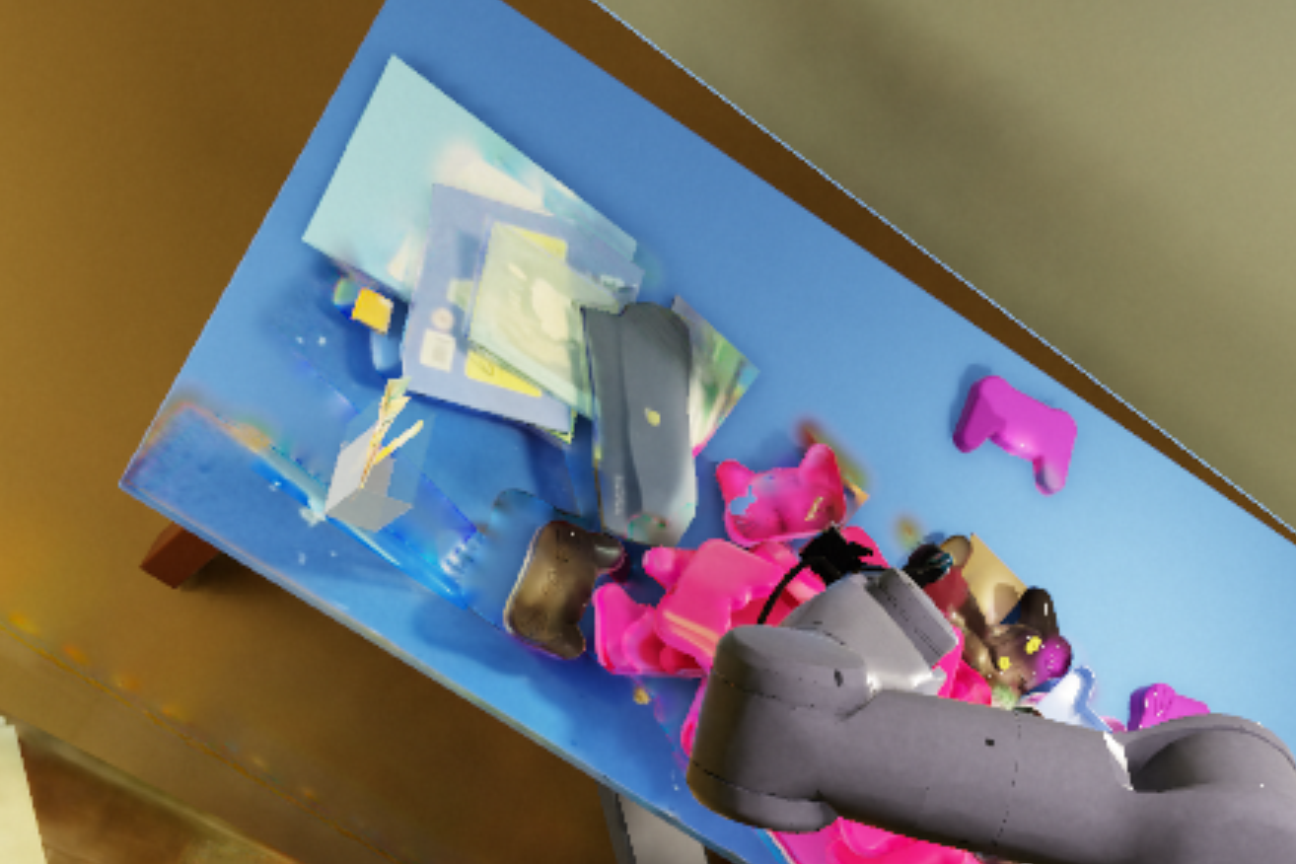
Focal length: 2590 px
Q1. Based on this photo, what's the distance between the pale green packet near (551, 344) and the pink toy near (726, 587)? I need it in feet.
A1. 0.9 ft

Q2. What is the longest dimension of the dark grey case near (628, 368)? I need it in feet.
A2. 0.7 ft

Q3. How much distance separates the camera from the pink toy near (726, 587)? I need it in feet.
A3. 7.6 ft

